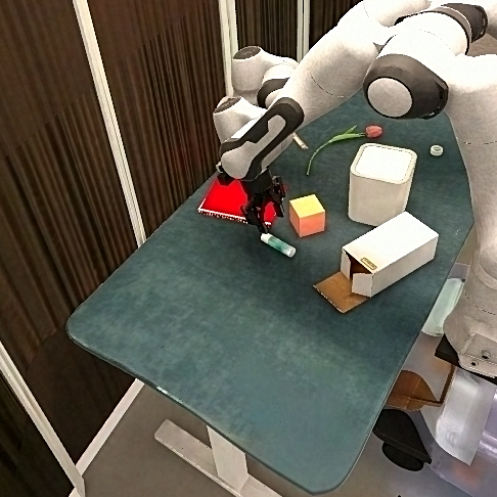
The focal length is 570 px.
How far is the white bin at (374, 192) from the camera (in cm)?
145.0
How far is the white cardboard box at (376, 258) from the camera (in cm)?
132.2
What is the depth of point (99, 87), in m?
1.365
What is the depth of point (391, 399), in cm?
143.2
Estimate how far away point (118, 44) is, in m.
1.406
